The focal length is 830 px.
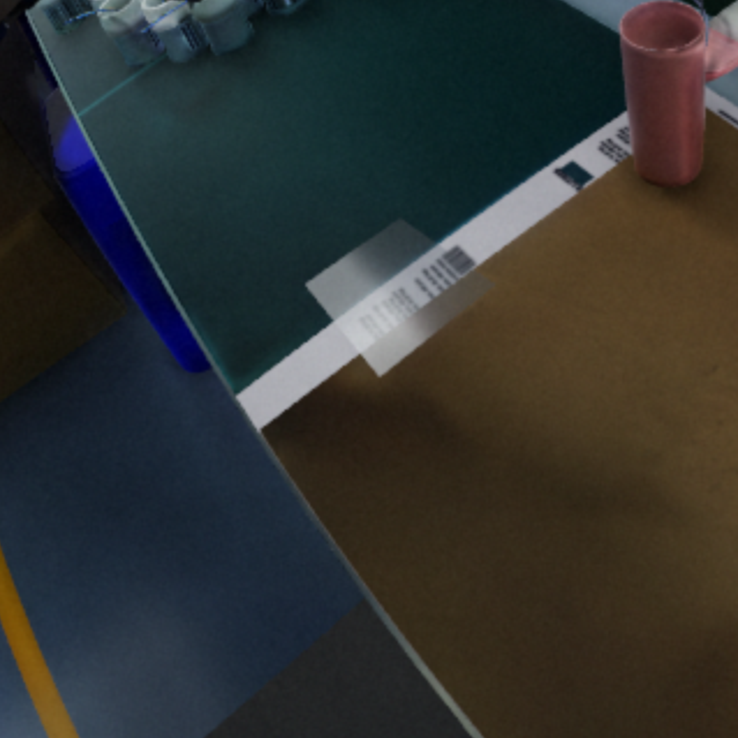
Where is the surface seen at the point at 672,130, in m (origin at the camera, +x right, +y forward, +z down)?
(0.139, 0.356, -0.111)

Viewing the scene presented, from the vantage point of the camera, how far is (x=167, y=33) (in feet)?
1.85

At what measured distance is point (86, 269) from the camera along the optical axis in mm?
1500

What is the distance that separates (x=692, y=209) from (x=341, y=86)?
0.802ft

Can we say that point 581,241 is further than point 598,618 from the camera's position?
Yes

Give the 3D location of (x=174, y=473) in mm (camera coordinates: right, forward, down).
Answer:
(-336, 1401, 178)

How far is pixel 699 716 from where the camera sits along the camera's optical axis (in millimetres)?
274

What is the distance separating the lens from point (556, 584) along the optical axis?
1.044 ft

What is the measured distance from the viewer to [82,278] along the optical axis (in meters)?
1.51

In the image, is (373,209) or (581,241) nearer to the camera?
(581,241)

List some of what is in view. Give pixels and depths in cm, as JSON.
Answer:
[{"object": "brown cardboard sheet", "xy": [632, 461], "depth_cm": 33.2}]

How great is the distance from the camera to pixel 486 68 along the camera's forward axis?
0.48 meters

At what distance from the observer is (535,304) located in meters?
0.39

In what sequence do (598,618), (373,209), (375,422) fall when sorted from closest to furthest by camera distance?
(598,618) < (375,422) < (373,209)

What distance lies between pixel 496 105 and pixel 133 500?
1.12 meters

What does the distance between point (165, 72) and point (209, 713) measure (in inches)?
36.94

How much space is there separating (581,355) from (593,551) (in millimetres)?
92

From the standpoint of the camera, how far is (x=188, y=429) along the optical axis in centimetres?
143.7
